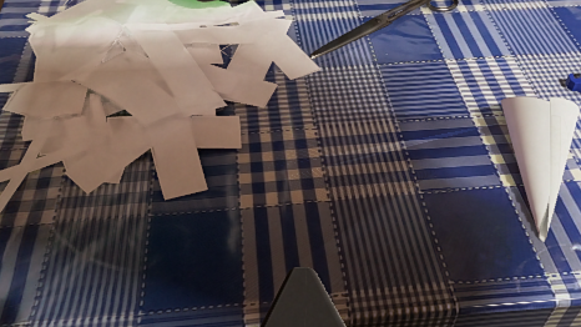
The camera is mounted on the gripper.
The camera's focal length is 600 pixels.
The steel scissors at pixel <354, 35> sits 55.0 cm from the camera.
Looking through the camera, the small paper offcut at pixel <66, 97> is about 47.8 cm away.
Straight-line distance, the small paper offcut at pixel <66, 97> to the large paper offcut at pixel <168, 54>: 9.2 cm.
